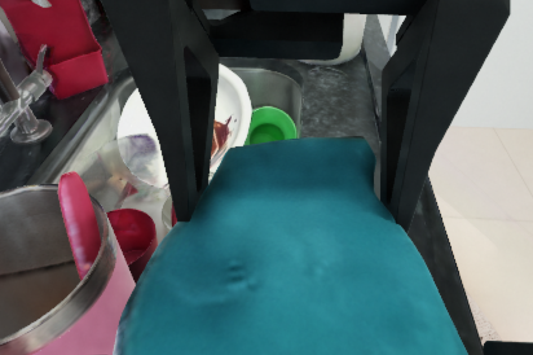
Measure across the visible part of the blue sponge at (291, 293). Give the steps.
True size ≈ 7.8 cm
Opposite edges: (124, 307), (434, 282)
Apparent size = √((434 - 124)² + (307 - 282)²) = 311 px
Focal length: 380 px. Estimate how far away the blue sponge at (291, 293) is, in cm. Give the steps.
Distance from the camera = focal length × true size / apparent size = 380 × 7.8 / 311 = 9.5 cm
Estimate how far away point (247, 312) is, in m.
0.090
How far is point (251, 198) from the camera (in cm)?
13.0
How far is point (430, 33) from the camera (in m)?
0.102
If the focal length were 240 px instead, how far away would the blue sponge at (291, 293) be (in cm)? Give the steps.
Distance from the camera = focal length × true size / apparent size = 240 × 7.8 / 311 = 6.0 cm
